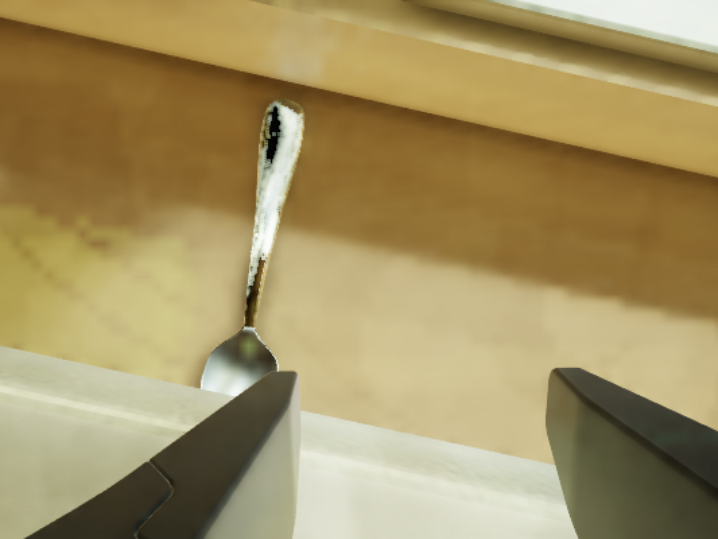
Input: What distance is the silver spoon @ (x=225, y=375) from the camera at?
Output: 35.9 centimetres
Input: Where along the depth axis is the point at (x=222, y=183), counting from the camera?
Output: 35.1 centimetres
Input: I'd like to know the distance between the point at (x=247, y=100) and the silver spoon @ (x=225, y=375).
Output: 13.3 centimetres
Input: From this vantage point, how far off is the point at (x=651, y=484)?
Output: 7.7 centimetres
